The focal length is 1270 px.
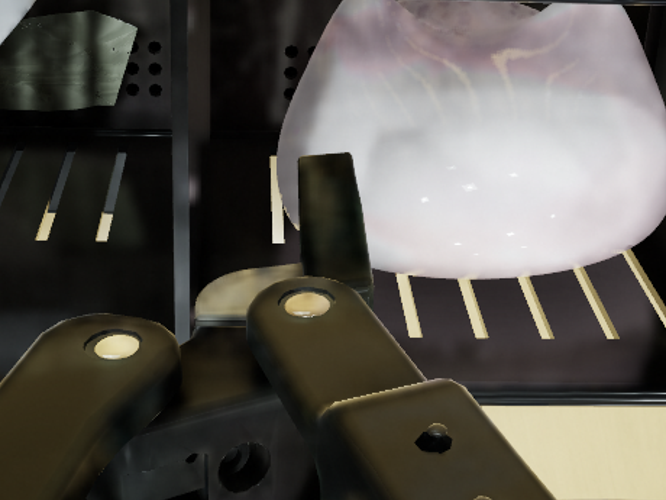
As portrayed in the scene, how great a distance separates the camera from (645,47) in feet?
0.840

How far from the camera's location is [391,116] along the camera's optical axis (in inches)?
7.45

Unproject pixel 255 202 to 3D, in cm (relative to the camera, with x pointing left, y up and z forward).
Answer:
(1.4, 0.9, 23.1)

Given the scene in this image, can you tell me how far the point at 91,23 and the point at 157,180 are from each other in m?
0.034

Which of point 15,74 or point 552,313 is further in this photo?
point 15,74

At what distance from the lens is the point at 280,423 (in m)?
0.122

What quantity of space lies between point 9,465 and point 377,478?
0.030 metres

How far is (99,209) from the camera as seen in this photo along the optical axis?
22.5 centimetres

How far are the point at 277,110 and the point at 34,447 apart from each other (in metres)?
0.160

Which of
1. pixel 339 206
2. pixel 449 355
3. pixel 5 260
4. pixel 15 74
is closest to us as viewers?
pixel 339 206

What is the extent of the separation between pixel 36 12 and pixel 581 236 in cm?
11.9

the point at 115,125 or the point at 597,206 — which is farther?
the point at 115,125

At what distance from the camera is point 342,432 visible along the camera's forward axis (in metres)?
0.100

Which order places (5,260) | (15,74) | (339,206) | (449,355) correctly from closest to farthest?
(339,206) < (449,355) < (5,260) < (15,74)

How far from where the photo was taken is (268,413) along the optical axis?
121mm

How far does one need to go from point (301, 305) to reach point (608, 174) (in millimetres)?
81

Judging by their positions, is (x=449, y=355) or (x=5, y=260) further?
(x=5, y=260)

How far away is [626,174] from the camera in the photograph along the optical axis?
191 millimetres

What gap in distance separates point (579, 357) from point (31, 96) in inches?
4.90

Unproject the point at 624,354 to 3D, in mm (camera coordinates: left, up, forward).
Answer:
(-43, -15, 188)

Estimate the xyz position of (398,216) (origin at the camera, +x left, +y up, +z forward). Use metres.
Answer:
(-0.010, 0.005, 0.186)

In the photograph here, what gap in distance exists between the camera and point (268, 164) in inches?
9.72

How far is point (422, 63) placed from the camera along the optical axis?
0.649 feet
